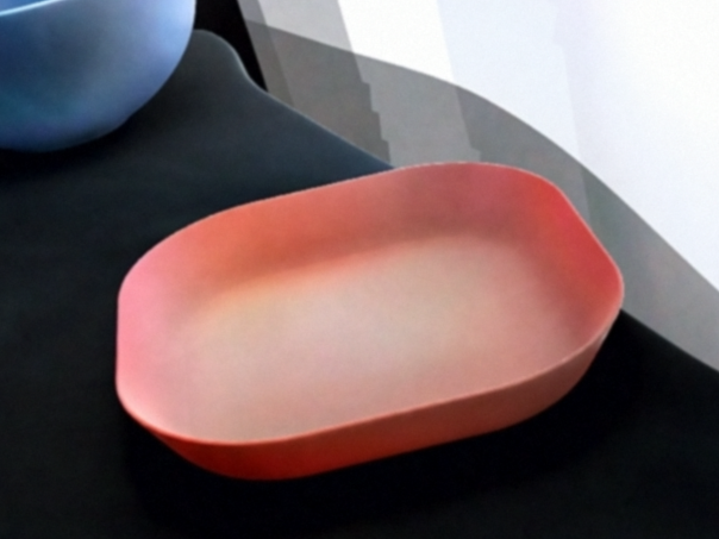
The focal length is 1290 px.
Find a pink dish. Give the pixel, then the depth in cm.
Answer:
(276, 369), 35.8 cm

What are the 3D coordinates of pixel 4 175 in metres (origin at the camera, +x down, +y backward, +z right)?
(-0.039, -0.534, -0.149)

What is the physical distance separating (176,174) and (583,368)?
232 millimetres

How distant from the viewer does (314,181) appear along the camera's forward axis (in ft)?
1.55

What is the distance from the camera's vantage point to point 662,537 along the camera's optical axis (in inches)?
10.88

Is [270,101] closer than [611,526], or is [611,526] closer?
[611,526]

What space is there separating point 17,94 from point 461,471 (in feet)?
0.89

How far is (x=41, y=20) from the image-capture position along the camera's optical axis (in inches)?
18.86

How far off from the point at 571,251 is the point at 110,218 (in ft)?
0.63

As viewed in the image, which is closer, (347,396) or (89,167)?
(347,396)

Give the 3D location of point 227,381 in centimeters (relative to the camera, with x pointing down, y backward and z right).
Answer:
(3.1, -35.8, -3.7)

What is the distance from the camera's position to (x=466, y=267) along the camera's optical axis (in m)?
0.39

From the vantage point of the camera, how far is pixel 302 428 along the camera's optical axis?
0.33 meters

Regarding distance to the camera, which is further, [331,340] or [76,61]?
[76,61]

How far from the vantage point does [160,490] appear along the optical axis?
0.32 meters

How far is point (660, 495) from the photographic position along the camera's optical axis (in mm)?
289

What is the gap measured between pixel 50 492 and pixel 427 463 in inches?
3.88

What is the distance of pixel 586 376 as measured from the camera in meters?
0.33
